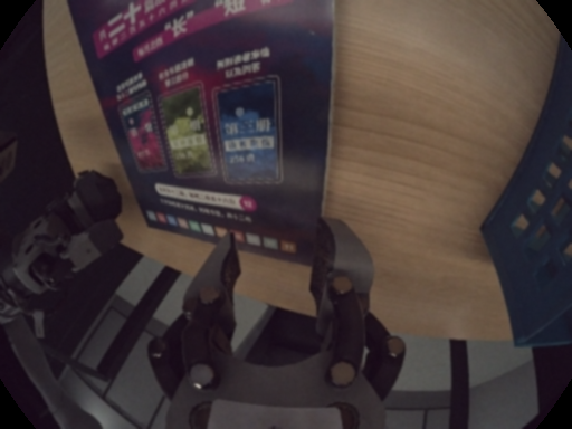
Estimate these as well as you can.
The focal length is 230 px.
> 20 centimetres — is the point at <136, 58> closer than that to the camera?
yes
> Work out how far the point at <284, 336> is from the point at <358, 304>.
53.9 centimetres
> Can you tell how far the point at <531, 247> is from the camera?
10.5 centimetres
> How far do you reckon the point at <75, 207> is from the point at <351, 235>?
24.6 centimetres
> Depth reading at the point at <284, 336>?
52.8 centimetres
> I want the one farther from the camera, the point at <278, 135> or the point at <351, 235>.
the point at <278, 135>
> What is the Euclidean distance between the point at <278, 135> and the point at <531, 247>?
21.6 centimetres
